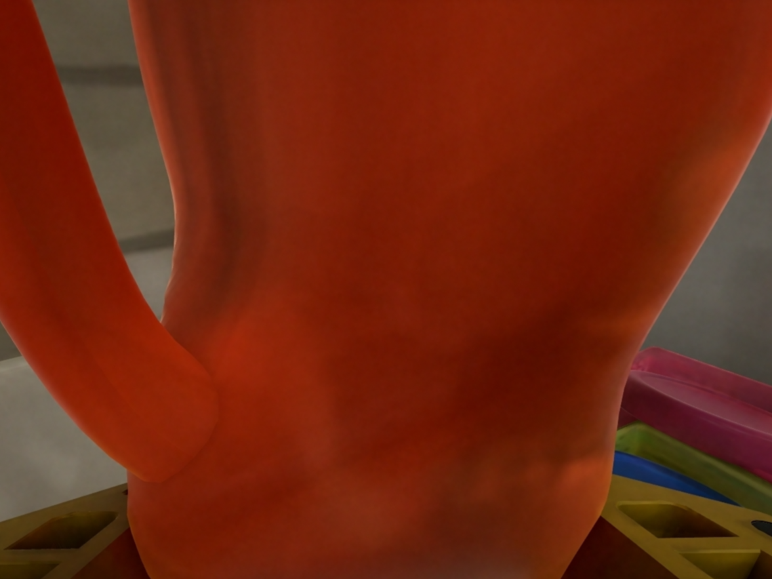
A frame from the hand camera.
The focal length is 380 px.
How far does the pink jar cover at pixel (x=692, y=419) sit to either side of the jaws?
Right 149 millimetres
Moving forward 100 millimetres along where it's aimed, does the hand stay short of the pink jar cover at pixel (x=692, y=419)?
No
